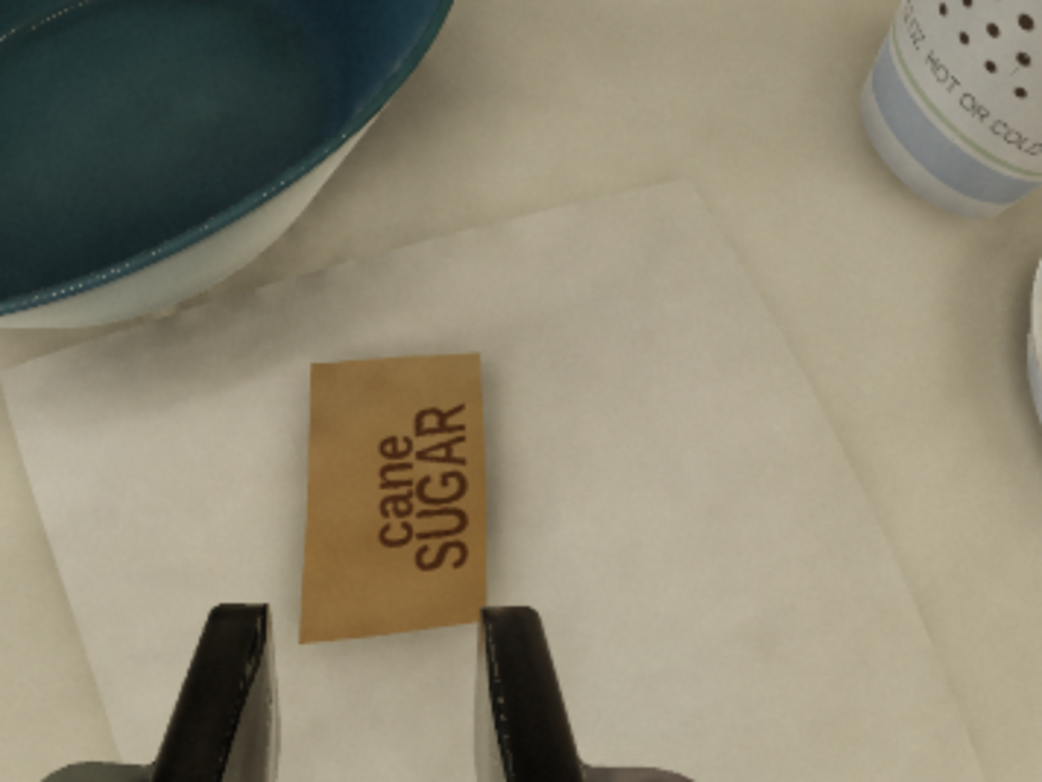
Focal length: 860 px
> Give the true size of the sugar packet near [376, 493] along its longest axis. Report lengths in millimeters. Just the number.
58
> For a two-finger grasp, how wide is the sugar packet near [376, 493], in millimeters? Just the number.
37
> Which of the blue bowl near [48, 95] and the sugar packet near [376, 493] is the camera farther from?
blue bowl
